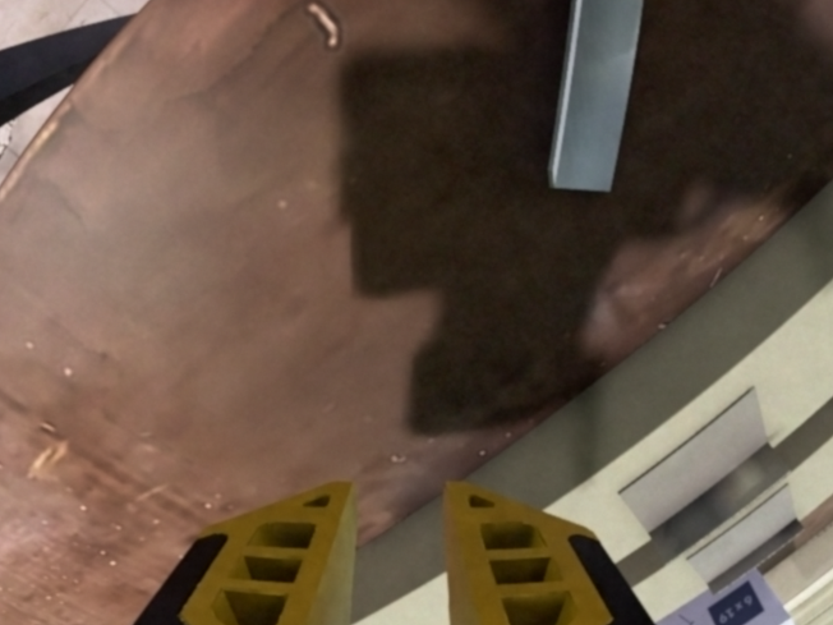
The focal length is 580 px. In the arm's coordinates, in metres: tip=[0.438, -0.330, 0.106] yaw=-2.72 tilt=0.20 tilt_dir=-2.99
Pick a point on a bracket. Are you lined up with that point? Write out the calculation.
Bracket: pixel (585, 151)
Going straight down, the gripper lands at: (358, 318)
Gap right in the picture ≈ 0.073 m
Gap up in the picture ≈ 0.055 m
Picture right, in the arm's axes = (cos(yaw), sin(yaw)) = (cos(-2.72), sin(-2.72)) = (-0.912, -0.409)
Picture up, in the arm's axes = (-sin(yaw), cos(yaw)) = (0.409, -0.912)
Move = gap right * picture right + gap up * picture up = 0.073 * (-0.912, -0.409) + 0.055 * (0.409, -0.912) = (-0.044, -0.080) m
New position = tip + move = (0.438, -0.330) + (-0.044, -0.080) = (0.394, -0.410) m
Length of the move = sqrt((-0.044)^2 + (-0.080)^2) = 0.091 m
Lined up (within 0.02 m)? 0.091 >= 0.02, so no
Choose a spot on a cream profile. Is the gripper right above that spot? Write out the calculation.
Cream profile: pixel (769, 340)
Going straight down, the gripper lands at: (358, 318)
Gap right in the picture ≈ 0.144 m
Gap up in the picture ≈ -0.002 m
Picture right, in the arm's axes = (cos(yaw), sin(yaw)) = (cos(-2.72), sin(-2.72)) = (-0.912, -0.409)
Picture up, in the arm's axes = (-sin(yaw), cos(yaw)) = (0.409, -0.912)
Move = gap right * picture right + gap up * picture up = 0.144 * (-0.912, -0.409) + (-0.002) * (0.409, -0.912) = (-0.132, -0.057) m
New position = tip + move = (0.438, -0.330) + (-0.132, -0.057) = (0.306, -0.387) m
Length of the move = sqrt((-0.132)^2 + (-0.057)^2) = 0.144 m
Lined up (within 0.02 m)? 0.144 >= 0.02, so no
